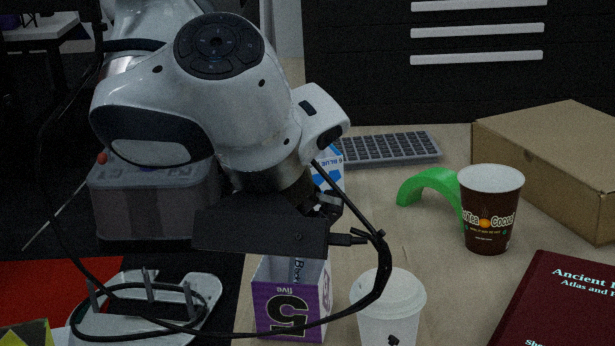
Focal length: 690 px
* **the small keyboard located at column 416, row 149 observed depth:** 124.8 centimetres.
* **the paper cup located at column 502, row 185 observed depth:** 97.4 centimetres.
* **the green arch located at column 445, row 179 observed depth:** 102.2 centimetres.
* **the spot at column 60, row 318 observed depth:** 235.2 centimetres.
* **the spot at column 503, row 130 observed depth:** 114.1 centimetres.
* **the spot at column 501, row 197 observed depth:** 90.4 centimetres.
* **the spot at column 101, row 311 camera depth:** 237.2 centimetres.
